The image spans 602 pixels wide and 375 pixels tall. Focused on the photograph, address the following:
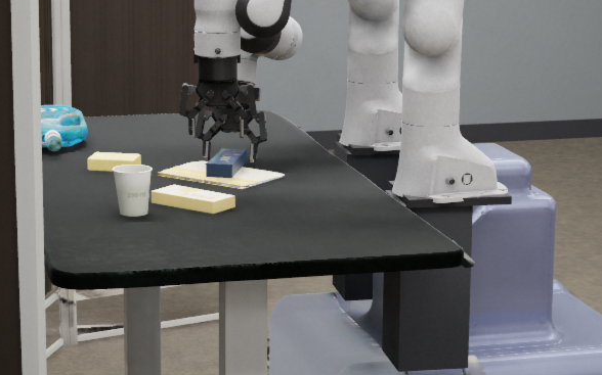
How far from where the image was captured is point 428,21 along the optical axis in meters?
3.40

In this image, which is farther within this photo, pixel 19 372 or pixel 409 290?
pixel 409 290

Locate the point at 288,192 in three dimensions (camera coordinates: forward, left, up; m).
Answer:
(3.618, 0.025, -0.010)

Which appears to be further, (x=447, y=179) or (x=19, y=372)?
(x=447, y=179)

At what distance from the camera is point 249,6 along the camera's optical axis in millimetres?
3381

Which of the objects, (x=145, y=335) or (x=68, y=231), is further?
(x=145, y=335)

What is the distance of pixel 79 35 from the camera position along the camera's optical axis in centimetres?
488.5

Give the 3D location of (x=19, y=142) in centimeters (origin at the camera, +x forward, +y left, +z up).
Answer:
(265.6, 40.4, 6.5)

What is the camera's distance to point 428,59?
11.637 ft

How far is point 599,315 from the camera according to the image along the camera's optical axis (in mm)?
4059

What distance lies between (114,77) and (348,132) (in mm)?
1123

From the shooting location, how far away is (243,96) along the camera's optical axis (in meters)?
3.78

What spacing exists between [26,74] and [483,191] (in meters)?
1.20

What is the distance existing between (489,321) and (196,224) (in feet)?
2.57

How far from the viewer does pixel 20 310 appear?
2714 mm

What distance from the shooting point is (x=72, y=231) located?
3298 millimetres

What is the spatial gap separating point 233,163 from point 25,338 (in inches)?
42.07
